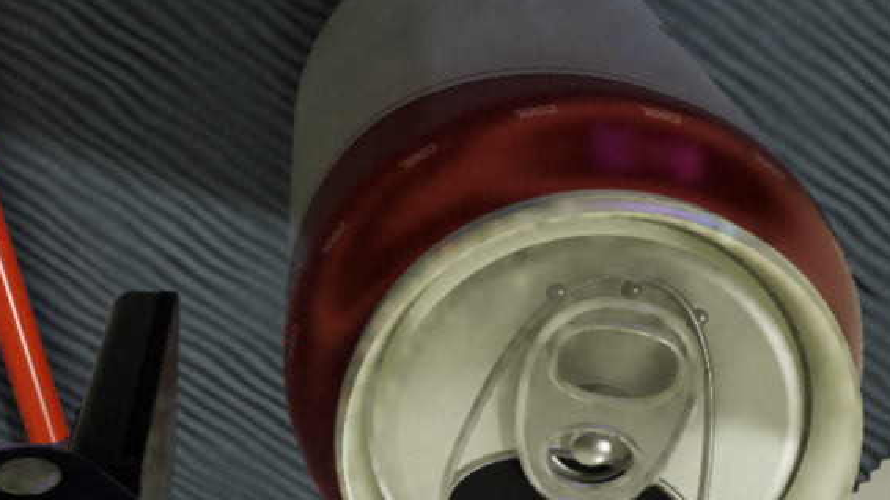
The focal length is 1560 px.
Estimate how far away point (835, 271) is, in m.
0.162
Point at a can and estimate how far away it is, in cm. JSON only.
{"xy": [544, 360], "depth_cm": 15.4}
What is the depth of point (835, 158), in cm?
27.1
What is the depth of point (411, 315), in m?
0.157
